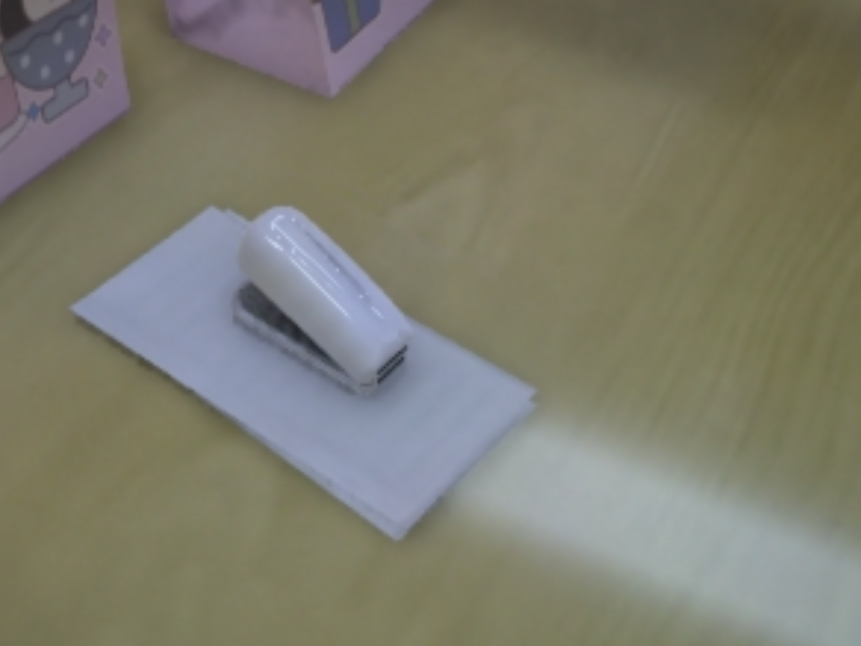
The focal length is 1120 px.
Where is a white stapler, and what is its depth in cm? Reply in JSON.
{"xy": [328, 293], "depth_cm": 33.4}
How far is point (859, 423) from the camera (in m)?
0.358
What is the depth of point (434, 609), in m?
0.306
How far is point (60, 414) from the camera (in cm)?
34.4
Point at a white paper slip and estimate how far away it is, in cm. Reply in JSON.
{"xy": [423, 417], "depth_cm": 34.4}
